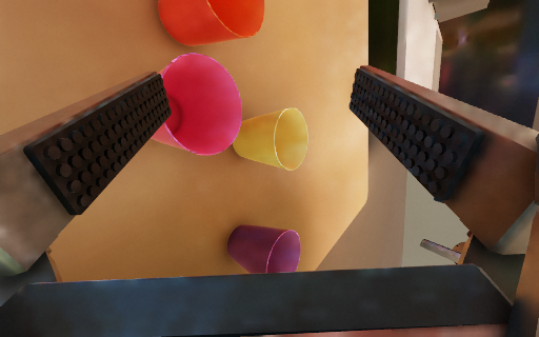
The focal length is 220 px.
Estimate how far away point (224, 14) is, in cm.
24.1
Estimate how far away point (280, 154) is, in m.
0.321
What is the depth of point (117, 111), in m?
0.072
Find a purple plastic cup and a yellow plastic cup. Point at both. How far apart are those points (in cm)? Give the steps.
Purple plastic cup: at (266, 242), depth ≈ 27.2 cm
Yellow plastic cup: at (265, 133), depth ≈ 25.7 cm
Gap across the image ≈ 13.1 cm
Depth gap = 27.2 - 25.7 = 1.5 cm
Total distance = √(gap across the image² + depth gap²) = √(13.1² + 1.5²) = 13.2 cm
